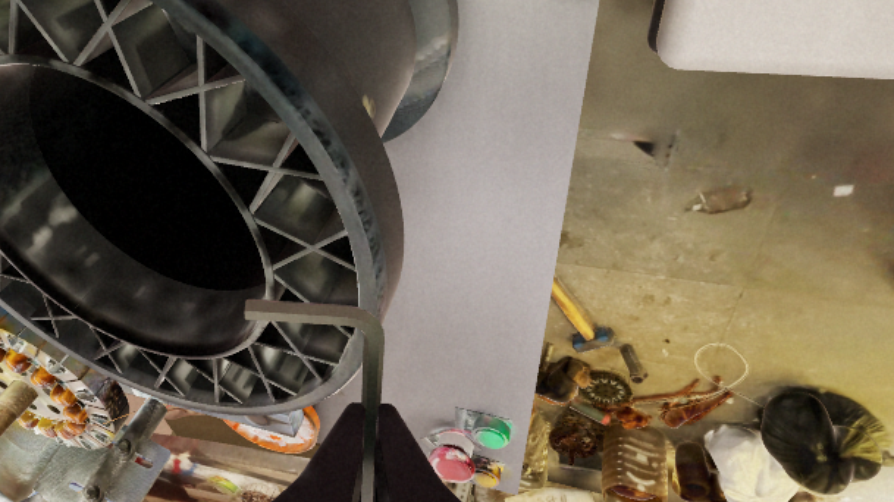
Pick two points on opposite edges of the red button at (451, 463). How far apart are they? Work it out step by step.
True size: about 3.7 cm
Opposite edges: (439, 447), (466, 482)
Size in pixels = sqrt((466 - 439)^2 + (482 - 447)^2) = 44 px
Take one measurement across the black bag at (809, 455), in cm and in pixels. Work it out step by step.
True size: about 15.9 cm
Opposite edges: (792, 479), (832, 424)
Size in pixels = sqrt((832 - 792)^2 + (479 - 424)^2) = 68 px
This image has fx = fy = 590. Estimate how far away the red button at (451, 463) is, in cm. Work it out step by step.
Depth = focal length * true size / size in pixels = 590 * 3.7 / 44 = 49.6 cm
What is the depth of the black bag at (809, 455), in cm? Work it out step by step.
Depth = focal length * true size / size in pixels = 590 * 15.9 / 68 = 138.0 cm
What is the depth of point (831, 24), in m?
0.74
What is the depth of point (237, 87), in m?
0.14
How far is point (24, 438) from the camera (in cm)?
43.7
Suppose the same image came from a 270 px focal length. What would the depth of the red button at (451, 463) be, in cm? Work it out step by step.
Depth = focal length * true size / size in pixels = 270 * 3.7 / 44 = 22.7 cm
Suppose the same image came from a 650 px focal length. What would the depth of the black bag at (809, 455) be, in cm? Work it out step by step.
Depth = focal length * true size / size in pixels = 650 * 15.9 / 68 = 152.0 cm
